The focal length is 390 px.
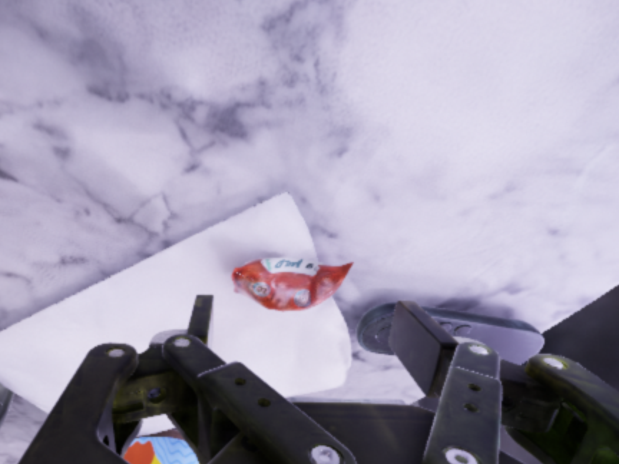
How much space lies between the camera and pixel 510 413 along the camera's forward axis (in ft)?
0.40

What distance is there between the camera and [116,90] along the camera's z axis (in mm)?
140

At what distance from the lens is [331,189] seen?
181 millimetres

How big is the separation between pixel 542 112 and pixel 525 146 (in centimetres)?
1.4

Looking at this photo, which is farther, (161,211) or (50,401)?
(50,401)

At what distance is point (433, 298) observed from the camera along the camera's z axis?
23.5 cm

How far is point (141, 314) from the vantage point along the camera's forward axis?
199 millimetres

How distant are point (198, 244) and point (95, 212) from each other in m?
0.05

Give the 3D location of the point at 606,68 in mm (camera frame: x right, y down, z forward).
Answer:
(101, -54, 173)

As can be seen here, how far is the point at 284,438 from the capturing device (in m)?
0.07

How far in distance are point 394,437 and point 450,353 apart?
0.06m

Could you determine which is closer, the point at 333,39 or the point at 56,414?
the point at 56,414

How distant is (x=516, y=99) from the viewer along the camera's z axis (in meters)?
0.17

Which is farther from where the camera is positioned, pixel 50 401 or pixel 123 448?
pixel 50 401

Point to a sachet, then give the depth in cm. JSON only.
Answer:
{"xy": [271, 282], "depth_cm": 18.0}

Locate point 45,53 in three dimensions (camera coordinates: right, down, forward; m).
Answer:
(-0.091, -0.060, 0.129)

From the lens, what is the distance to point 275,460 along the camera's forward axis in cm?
6.9

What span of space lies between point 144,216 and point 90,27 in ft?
0.24
